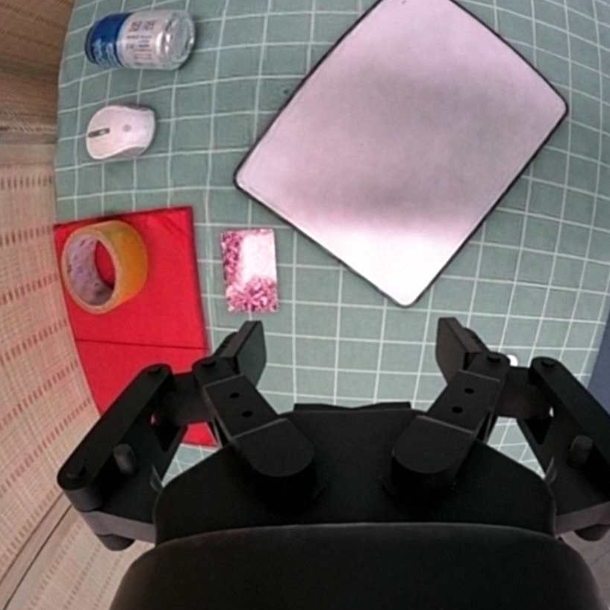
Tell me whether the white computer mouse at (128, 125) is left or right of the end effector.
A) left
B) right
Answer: A) left
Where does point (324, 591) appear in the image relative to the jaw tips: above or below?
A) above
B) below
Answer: B) below
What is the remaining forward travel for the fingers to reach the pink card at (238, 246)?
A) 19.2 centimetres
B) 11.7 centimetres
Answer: A) 19.2 centimetres
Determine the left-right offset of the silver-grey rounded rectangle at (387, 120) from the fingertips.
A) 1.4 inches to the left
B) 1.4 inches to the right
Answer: B) 1.4 inches to the right
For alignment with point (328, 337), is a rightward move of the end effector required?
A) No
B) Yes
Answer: A) No
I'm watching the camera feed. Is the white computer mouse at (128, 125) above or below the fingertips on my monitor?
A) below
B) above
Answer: B) above
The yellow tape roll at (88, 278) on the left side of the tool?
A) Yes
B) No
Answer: A) Yes
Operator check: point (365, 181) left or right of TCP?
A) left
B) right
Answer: B) right
